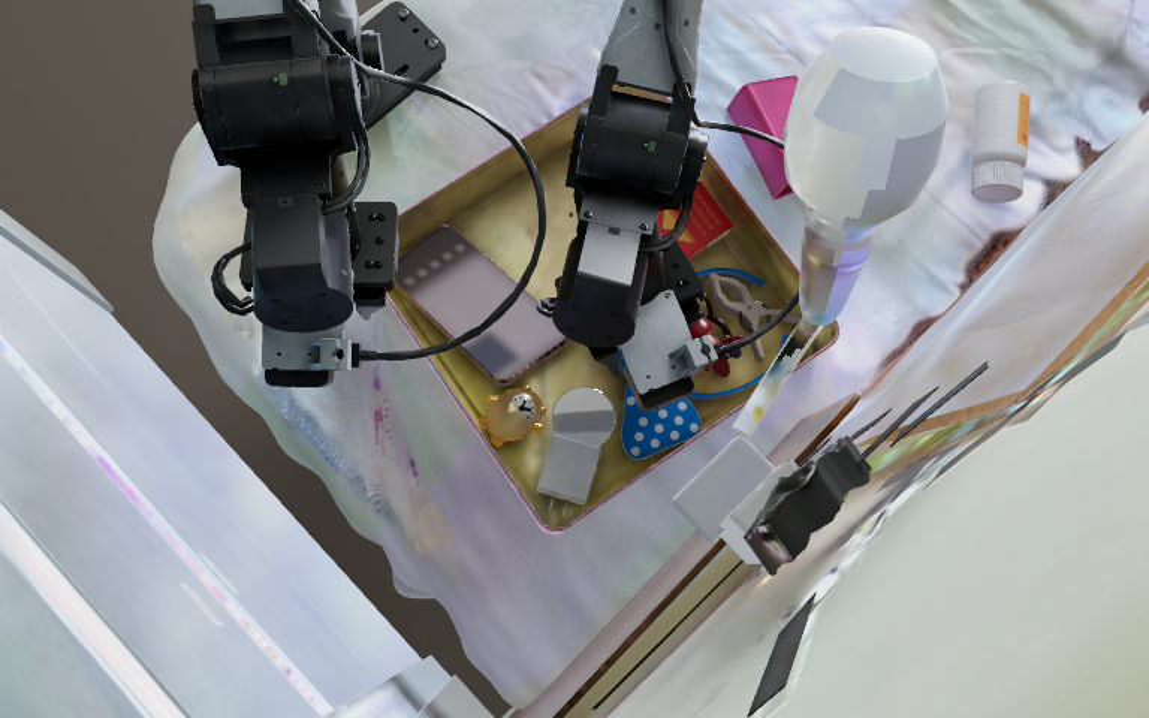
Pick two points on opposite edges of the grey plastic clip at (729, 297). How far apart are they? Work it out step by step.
Real size ≈ 6.1 cm
Edges: (706, 281), (761, 320)
Size in the image = √((761 - 706)² + (320 - 281)²) = 67 px
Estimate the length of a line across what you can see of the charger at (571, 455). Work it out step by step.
Real size ≈ 9.8 cm
Edges: (559, 497), (593, 387)
Size in the image = √((593 - 559)² + (497 - 387)²) = 115 px
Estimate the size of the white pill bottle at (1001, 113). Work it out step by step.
Real size ≈ 7.6 cm
Edges: (998, 164), (1003, 81)
Size in the image = √((1003 - 998)² + (164 - 81)²) = 83 px
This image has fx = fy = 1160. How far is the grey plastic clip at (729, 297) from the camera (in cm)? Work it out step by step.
Distance = focal length · real size / size in the image = 1160 · 6.1 / 67 = 105.6 cm
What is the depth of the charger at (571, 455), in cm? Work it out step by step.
Distance = focal length · real size / size in the image = 1160 · 9.8 / 115 = 98.9 cm
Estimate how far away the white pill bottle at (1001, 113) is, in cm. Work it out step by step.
Distance = focal length · real size / size in the image = 1160 · 7.6 / 83 = 106.2 cm
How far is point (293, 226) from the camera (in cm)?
64.5
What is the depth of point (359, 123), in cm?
65.6
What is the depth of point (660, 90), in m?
0.733
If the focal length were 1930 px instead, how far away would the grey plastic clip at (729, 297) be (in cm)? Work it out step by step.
Distance = focal length · real size / size in the image = 1930 · 6.1 / 67 = 175.7 cm
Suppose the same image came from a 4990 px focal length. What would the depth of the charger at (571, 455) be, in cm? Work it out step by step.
Distance = focal length · real size / size in the image = 4990 · 9.8 / 115 = 425.2 cm
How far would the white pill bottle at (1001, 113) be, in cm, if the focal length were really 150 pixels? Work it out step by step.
Distance = focal length · real size / size in the image = 150 · 7.6 / 83 = 13.7 cm
